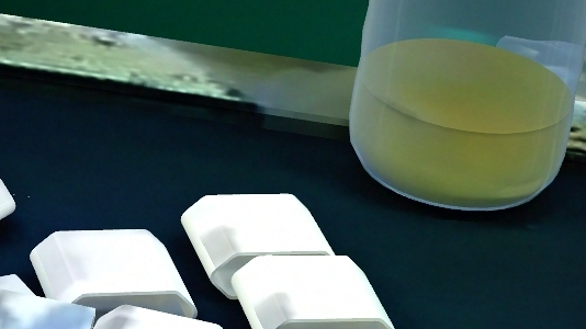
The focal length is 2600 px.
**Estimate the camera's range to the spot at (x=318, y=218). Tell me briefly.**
About 27.7 inches from the camera.

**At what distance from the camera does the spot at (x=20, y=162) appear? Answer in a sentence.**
I'd estimate 27.9 inches.

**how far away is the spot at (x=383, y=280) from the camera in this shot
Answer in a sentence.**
Its depth is about 26.7 inches.

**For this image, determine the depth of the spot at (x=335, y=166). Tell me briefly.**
About 28.8 inches.

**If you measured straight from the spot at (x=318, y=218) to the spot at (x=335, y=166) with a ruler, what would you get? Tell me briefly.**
approx 1.3 inches

